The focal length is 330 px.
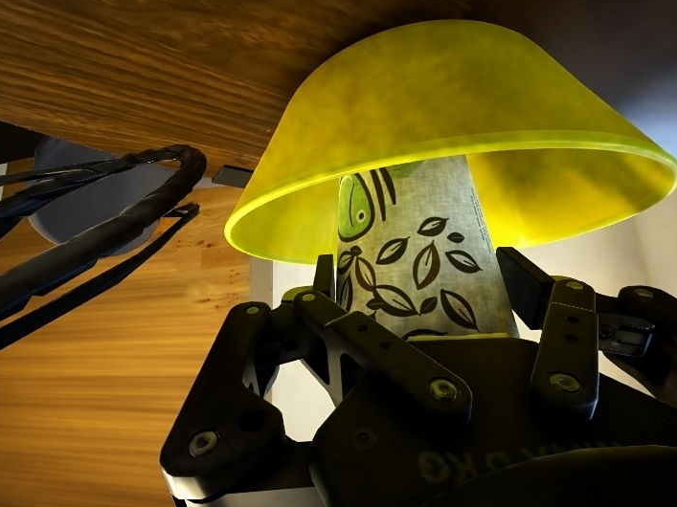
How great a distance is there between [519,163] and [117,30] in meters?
0.191

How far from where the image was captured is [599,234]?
1.308 meters

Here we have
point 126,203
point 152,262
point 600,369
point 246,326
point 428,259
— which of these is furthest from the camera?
point 152,262

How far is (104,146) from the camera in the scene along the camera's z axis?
0.603ft

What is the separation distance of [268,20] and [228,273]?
1694mm

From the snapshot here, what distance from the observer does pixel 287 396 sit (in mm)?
1513

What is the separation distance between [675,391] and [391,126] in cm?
11.0

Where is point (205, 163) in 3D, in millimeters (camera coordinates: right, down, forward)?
(-35, -24, 86)

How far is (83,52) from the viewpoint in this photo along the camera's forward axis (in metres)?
0.120

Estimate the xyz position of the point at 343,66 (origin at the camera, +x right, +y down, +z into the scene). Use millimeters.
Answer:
(1, -62, 107)

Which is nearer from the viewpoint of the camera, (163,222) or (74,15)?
(74,15)

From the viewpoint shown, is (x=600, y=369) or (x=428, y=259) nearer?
(x=428, y=259)

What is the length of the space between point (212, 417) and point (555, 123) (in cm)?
10.0

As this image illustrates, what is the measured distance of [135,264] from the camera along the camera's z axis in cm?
7.0

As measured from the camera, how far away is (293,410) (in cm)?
149.5

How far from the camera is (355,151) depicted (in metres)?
0.079

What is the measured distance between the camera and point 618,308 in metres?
0.109
